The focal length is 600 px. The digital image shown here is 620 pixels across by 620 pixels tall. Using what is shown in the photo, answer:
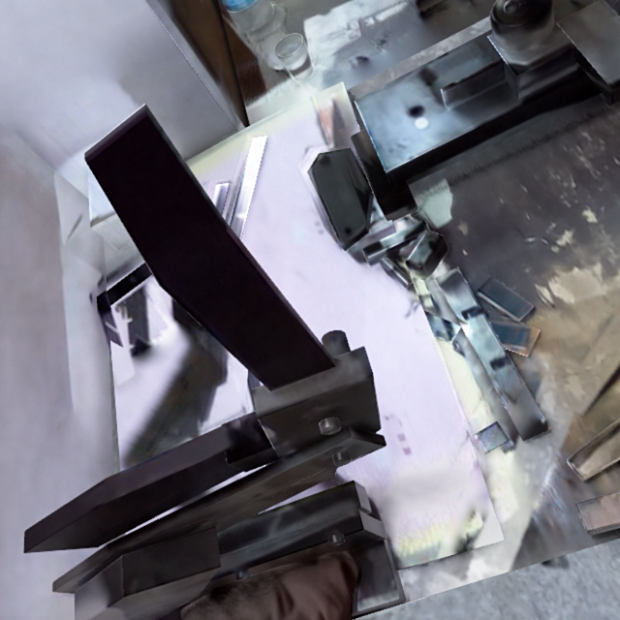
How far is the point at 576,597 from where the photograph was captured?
1.414ft

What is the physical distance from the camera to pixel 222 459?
16.59 inches

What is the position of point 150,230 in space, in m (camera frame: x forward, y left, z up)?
(0.220, 0.059, 0.030)

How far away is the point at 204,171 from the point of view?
2.692ft

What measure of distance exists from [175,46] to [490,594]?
66.2 centimetres

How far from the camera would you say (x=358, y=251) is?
2.161 feet

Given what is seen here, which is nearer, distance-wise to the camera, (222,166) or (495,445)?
(495,445)

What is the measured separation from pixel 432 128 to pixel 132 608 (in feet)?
1.718

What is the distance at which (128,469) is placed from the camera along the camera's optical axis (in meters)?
0.443

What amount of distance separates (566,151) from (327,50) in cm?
48.8

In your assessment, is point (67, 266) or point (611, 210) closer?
point (611, 210)

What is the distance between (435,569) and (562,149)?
439mm

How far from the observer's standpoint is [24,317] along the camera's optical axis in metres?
0.641

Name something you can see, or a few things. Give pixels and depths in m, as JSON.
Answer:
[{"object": "long narrow brown strip", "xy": [606, 454], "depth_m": 0.467}, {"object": "drinking glass", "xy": [300, 60], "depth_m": 0.924}, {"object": "steel strip", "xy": [475, 315], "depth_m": 0.579}, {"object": "black lever", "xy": [173, 204], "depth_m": 0.212}]

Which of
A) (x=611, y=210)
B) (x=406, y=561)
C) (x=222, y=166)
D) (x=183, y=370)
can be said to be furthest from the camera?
(x=222, y=166)

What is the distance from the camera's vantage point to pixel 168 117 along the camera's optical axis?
0.790 meters

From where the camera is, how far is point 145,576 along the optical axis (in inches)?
17.38

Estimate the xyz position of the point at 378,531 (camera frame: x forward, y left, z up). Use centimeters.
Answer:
(49.6, -5.7, -18.4)
